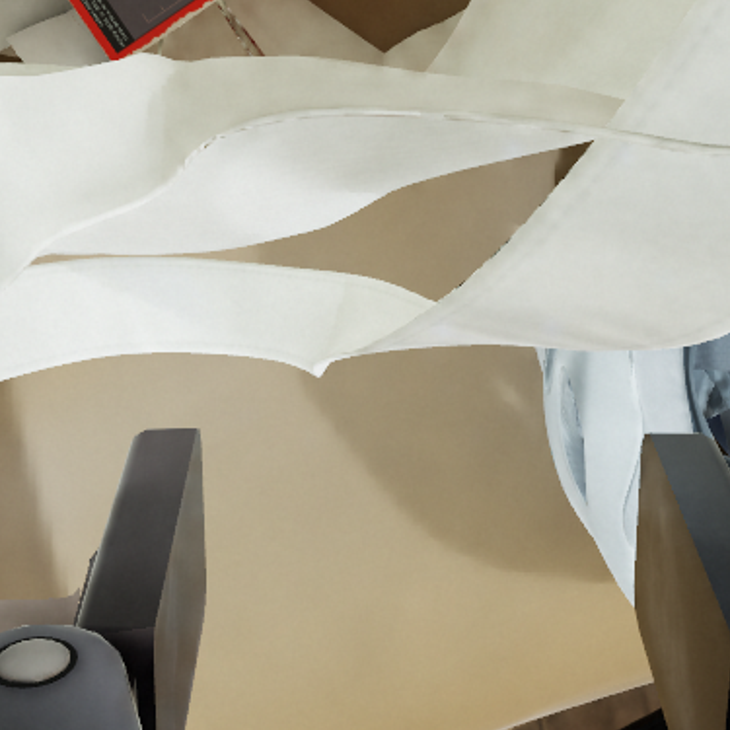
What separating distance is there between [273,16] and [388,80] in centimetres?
30.3

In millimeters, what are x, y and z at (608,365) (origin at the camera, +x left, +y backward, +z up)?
(-72, -410, 0)

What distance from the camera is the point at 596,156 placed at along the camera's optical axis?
180 mm

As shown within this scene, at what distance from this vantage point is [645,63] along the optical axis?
0.295 meters

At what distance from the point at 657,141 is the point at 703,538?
2.98 inches

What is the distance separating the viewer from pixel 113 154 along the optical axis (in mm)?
191

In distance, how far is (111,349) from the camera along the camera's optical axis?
416 mm

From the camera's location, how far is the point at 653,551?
129mm

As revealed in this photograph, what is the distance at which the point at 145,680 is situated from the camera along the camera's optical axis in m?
0.100

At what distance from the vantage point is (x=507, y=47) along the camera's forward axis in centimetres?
38.3

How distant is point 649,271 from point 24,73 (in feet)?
0.314

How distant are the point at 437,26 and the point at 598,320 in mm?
309

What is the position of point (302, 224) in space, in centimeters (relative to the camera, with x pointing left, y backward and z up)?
(1.6, -36.5, 3.7)

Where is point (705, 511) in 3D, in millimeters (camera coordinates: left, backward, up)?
(-29, -117, -12)

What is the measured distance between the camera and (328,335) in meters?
0.371

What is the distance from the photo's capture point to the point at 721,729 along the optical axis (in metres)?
0.103

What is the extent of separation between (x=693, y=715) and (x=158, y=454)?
0.052 meters
